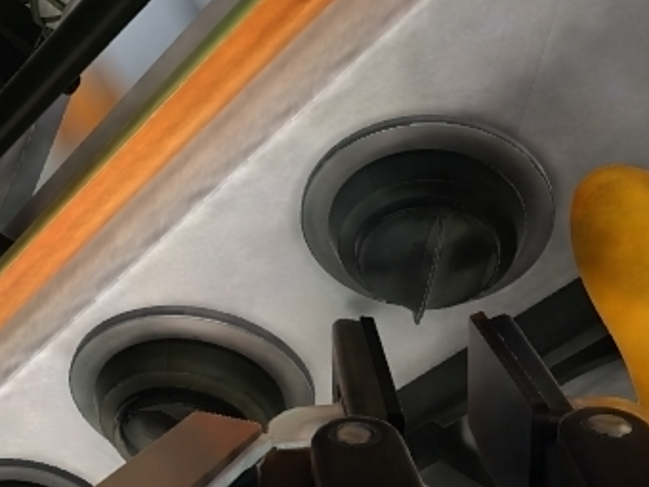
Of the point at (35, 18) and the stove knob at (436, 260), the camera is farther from the point at (35, 18).
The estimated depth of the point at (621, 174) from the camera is 15.2 cm.
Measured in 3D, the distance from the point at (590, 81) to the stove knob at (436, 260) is 4.2 cm.
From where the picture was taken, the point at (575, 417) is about 13.2 cm away.
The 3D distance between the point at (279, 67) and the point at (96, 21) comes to 8.6 cm.
